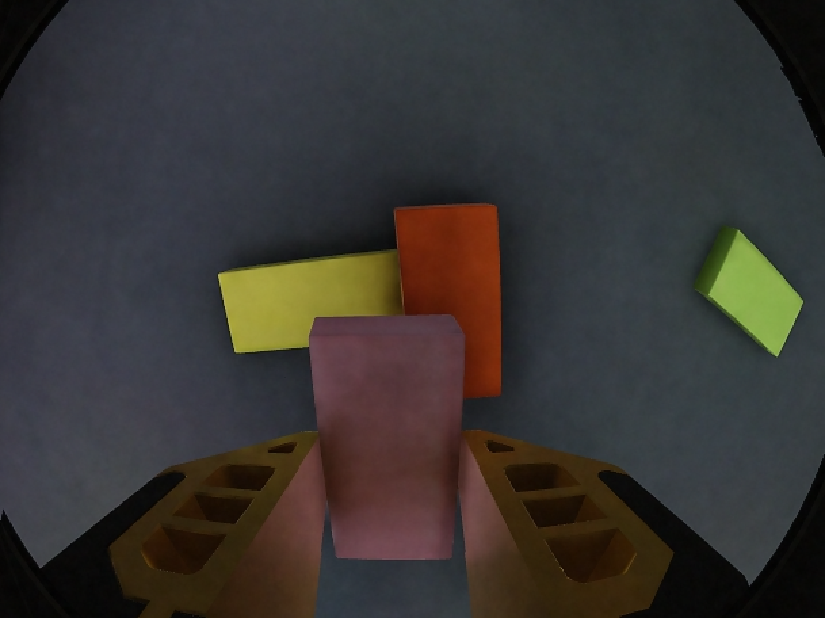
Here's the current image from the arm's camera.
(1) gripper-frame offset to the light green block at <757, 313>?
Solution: right by 0.157 m; up by 0.011 m; forward by 0.054 m
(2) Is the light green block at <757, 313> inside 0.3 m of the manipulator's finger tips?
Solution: yes
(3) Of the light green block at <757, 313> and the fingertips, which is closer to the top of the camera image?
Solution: the light green block at <757, 313>
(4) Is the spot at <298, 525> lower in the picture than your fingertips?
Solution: yes
